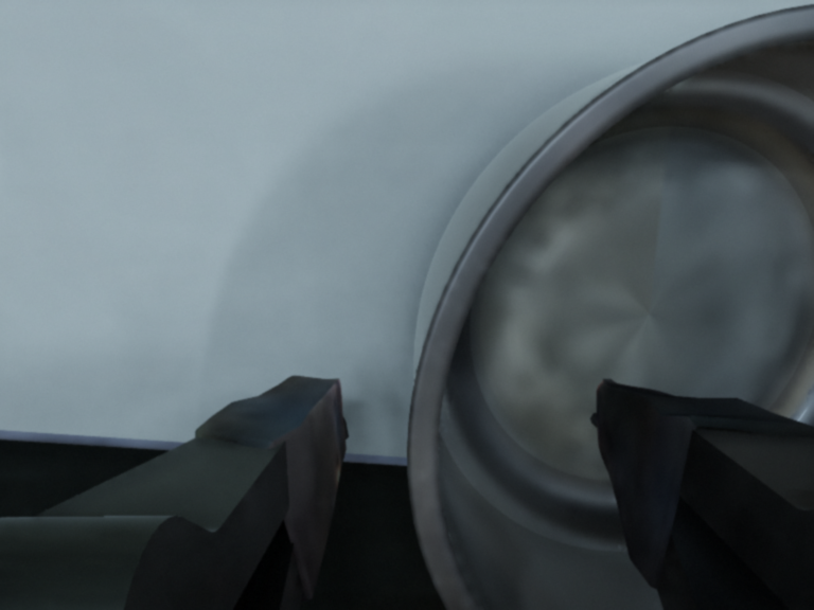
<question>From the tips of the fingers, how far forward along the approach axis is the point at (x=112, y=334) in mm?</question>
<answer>About 31 mm.</answer>
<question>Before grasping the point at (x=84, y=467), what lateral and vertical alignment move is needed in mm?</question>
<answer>74 mm to the left, then 30 mm down.</answer>
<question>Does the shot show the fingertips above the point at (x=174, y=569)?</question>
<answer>Yes.</answer>
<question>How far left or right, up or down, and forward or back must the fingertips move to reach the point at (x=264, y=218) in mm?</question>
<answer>35 mm to the left, then 21 mm up, then 37 mm forward.</answer>
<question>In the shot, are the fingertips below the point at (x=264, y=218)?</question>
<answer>Yes.</answer>
